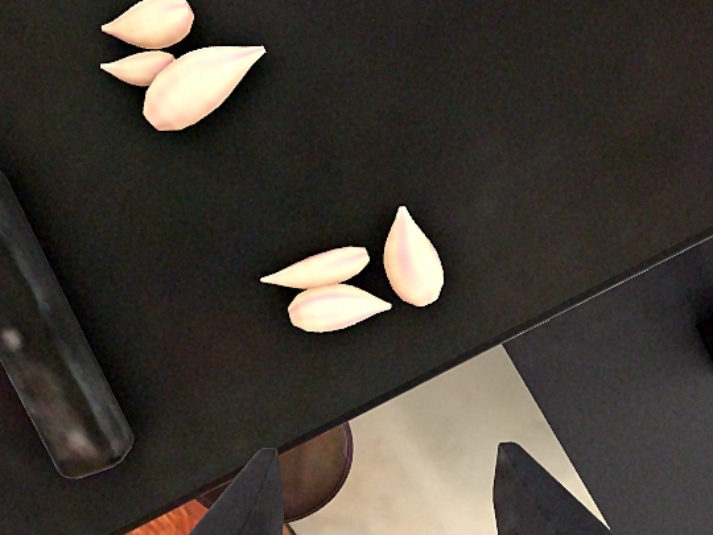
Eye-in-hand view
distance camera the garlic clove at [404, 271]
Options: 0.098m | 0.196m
0.196m
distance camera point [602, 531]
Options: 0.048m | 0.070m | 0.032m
0.070m
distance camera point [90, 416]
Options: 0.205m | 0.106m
0.205m
